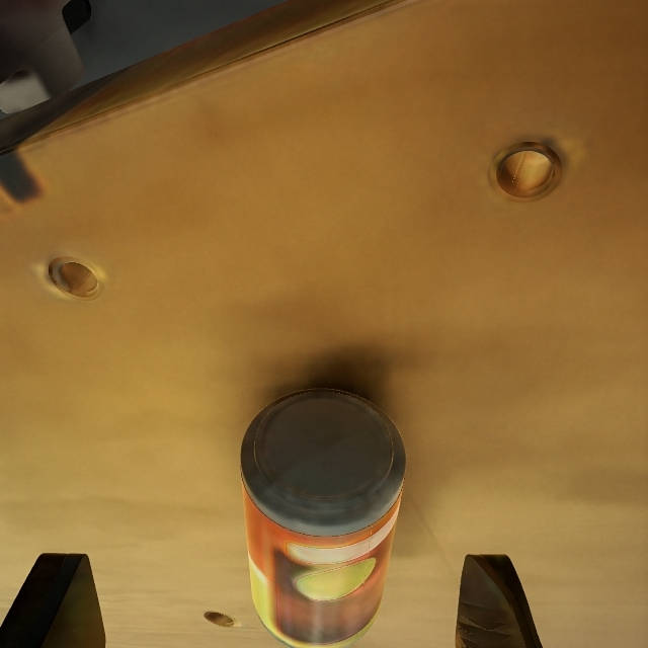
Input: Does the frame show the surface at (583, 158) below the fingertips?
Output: no
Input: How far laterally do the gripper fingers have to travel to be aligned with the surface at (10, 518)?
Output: 8.0 cm left
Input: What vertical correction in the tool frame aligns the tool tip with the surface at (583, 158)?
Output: 6.4 cm up
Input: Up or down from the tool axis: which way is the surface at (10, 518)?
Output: down
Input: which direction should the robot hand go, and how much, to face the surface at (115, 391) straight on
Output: 3.6 cm left / 0.8 cm up
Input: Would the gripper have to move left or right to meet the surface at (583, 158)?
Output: right
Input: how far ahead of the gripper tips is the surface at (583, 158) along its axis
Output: 0.8 cm
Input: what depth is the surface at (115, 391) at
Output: 14.3 cm
